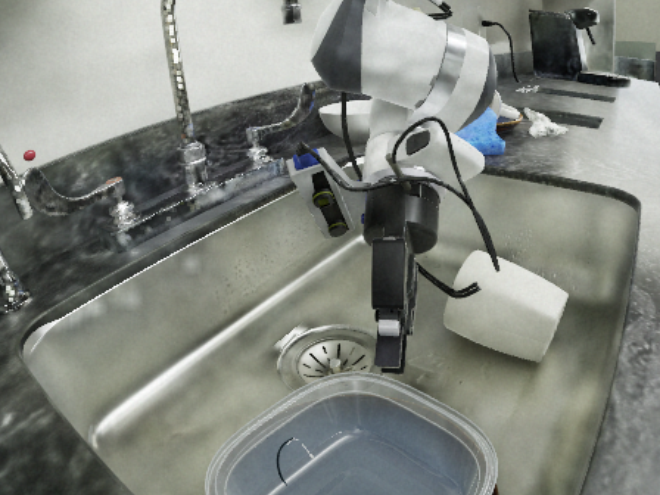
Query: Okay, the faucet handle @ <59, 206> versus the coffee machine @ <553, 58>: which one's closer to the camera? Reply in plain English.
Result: The faucet handle, by the look of it.
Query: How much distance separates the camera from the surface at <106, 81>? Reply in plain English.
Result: Close to 46 centimeters.
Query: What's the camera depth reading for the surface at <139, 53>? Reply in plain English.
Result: Close to 49 centimeters.
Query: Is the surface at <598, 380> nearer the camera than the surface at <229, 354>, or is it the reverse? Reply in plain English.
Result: The surface at <598, 380> is nearer the lens.
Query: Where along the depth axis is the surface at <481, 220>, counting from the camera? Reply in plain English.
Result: That's 35 centimeters.
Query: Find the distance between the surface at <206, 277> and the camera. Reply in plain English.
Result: Around 48 centimeters.
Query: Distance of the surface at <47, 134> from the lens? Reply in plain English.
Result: It's about 42 centimeters away.
